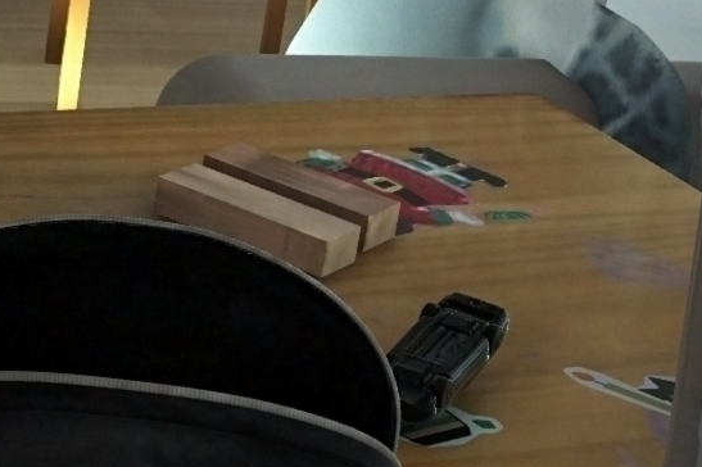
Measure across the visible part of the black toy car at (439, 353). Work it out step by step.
Actual size ≈ 2.7 cm
Edges: (409, 329), (473, 380)
Size in pixels = sqrt((473 - 409)^2 + (380 - 329)^2) = 82 px
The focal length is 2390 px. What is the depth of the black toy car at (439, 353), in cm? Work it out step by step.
Depth = focal length * actual size / size in pixels = 2390 * 2.7 / 82 = 78.7 cm
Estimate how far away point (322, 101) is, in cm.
105.4
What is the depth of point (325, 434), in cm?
62.2
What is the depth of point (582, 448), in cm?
77.3
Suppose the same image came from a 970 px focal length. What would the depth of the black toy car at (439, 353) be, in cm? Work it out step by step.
Depth = focal length * actual size / size in pixels = 970 * 2.7 / 82 = 31.9 cm
